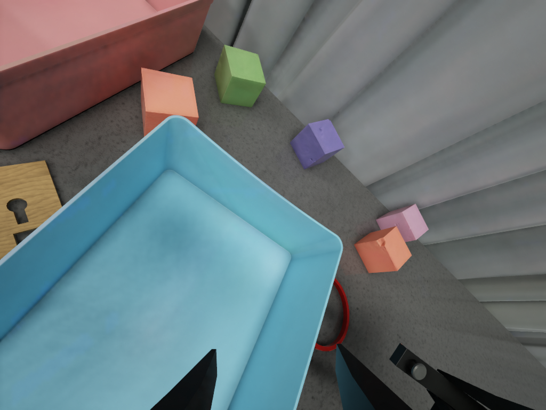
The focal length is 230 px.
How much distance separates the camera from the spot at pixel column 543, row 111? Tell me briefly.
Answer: It's about 32.5 cm away.
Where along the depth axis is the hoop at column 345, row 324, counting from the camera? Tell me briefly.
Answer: Approximately 37.0 cm.
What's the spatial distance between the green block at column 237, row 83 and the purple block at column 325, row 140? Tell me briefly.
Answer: Looks like 17.4 cm.
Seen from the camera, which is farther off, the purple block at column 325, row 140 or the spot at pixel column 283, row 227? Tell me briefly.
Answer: I think the purple block at column 325, row 140.
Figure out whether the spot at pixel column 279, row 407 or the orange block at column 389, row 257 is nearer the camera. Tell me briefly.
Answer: The closer one is the spot at pixel column 279, row 407.
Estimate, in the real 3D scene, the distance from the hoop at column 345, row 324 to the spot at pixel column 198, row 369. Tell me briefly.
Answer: 36.5 cm or so.
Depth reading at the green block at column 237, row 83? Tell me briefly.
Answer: Around 36.5 cm.
